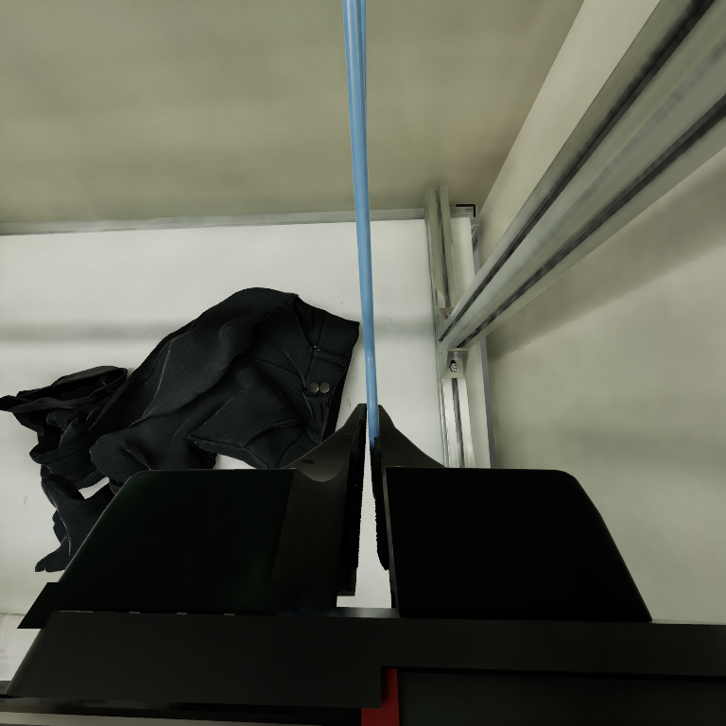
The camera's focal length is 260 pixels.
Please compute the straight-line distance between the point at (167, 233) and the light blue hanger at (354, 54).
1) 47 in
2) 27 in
2

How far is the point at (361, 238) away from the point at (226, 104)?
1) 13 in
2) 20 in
2

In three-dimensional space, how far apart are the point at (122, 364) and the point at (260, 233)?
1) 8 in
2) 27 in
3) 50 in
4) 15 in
4

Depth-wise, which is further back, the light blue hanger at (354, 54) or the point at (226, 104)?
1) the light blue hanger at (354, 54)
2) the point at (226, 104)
2

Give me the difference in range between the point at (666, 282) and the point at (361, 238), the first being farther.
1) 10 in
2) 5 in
2

